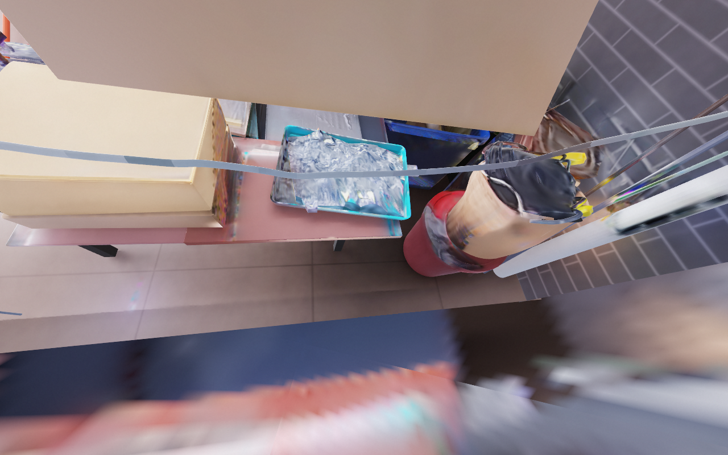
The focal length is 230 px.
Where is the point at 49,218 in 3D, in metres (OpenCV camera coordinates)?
(-0.454, -0.013, 0.335)

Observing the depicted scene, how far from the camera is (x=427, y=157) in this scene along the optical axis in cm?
114.2

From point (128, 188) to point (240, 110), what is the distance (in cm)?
33.5

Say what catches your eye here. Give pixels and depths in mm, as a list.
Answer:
- tan container (487, 224): 670 mm
- cable (96, 157): 234 mm

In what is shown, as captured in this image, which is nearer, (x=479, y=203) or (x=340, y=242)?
(x=479, y=203)

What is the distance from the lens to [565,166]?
31.63 inches

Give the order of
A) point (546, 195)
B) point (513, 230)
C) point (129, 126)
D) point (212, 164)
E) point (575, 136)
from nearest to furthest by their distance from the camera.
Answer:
1. point (212, 164)
2. point (129, 126)
3. point (546, 195)
4. point (513, 230)
5. point (575, 136)

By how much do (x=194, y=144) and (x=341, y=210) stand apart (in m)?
0.26

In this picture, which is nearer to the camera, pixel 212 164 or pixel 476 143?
pixel 212 164

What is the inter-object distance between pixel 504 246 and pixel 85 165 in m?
0.92

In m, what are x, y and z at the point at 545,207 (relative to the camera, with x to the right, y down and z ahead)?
(0.457, -0.049, 0.582)

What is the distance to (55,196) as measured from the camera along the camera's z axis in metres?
0.30

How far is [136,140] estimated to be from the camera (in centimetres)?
31.3

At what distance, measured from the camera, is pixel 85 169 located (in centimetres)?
28.2

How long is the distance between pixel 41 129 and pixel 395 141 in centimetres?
96.9

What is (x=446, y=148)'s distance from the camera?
1.08 meters

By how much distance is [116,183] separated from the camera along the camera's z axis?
29.2 cm

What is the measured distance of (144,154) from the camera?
1.006 ft
